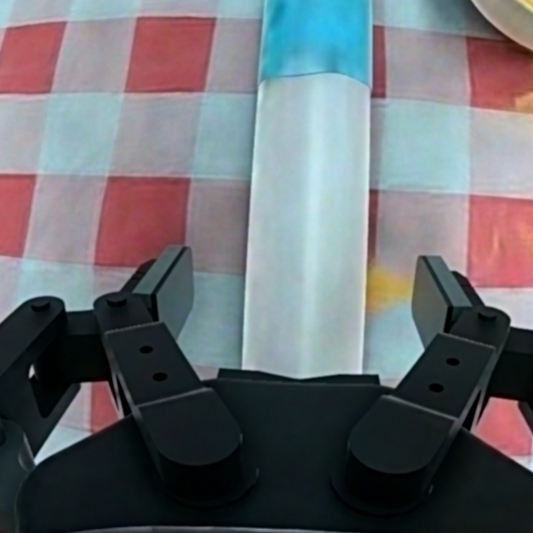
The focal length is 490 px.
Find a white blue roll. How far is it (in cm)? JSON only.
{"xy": [304, 312], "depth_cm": 15.4}
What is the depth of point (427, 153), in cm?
20.6
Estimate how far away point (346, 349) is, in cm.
15.7
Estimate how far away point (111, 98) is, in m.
0.21
